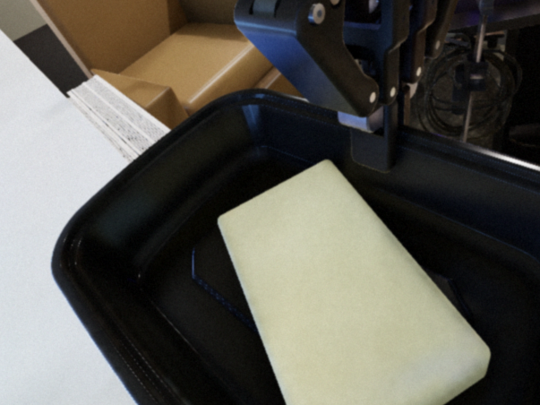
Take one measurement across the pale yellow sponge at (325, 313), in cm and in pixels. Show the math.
Actual size ≈ 6.6 cm
Endpoints: (267, 354), (410, 255)
Apparent size = √((410 - 267)² + (354 - 255)²) = 174 px
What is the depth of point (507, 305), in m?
0.153
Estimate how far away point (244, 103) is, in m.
0.237
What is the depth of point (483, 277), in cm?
16.3
